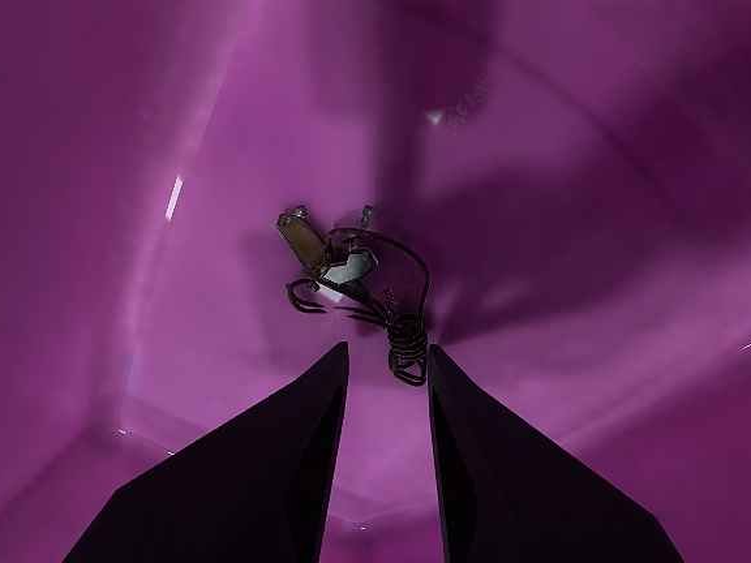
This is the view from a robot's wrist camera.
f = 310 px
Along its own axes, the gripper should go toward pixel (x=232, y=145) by 46 millimetres left and 71 millimetres up.
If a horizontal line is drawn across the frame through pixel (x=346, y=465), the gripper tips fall above it.
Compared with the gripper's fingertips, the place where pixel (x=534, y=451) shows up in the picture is lower.
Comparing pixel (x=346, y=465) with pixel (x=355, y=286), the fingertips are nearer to pixel (x=355, y=286).
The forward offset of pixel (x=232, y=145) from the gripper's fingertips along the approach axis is 8 millimetres.
